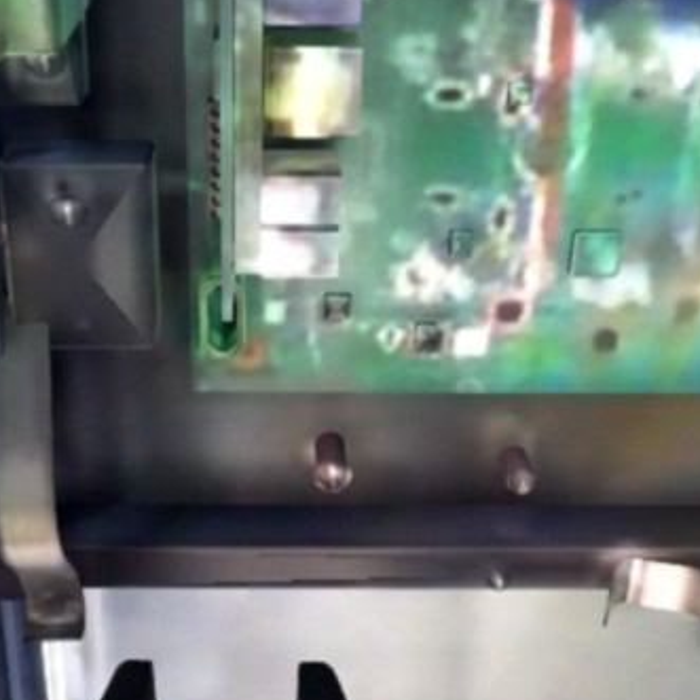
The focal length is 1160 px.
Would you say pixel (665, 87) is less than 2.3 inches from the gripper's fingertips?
No.
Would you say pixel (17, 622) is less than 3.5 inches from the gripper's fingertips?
No.
